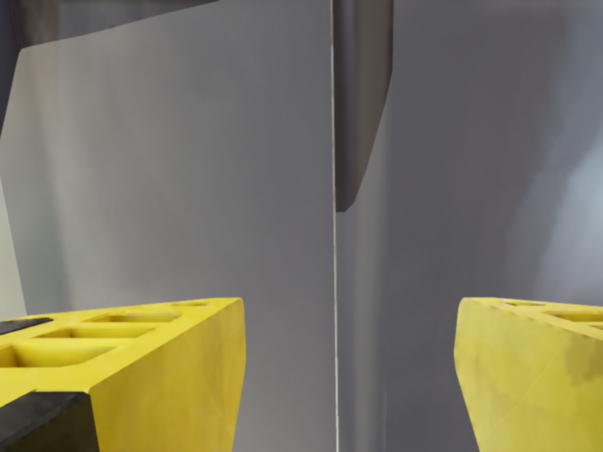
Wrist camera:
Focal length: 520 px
### From the viewpoint of this shot, is pixel (476, 328) under 1 inch away? Answer yes or no.
No

### does pixel (213, 306) sit further than 7 inches away from the lens
Answer yes or no.
No

### From the camera, how far is pixel (172, 304)?
Pixel (172, 304) sits about 3.3 inches away.

### How far apart are pixel (476, 328) and pixel (491, 424) in real space, point to point?
Around 0.6 inches, point to point.

### Compute the depth of pixel (160, 314) in camera coordinates.
3.0 inches from the camera.

### Would pixel (551, 448) be more than 2 inches from the camera in this shot? Answer yes or no.
Yes

### Give an estimate of the distance between pixel (551, 448) and pixel (484, 337).
They're about 0.9 inches apart.

### What's the camera's distance to pixel (484, 337)?
3.3 inches or so.

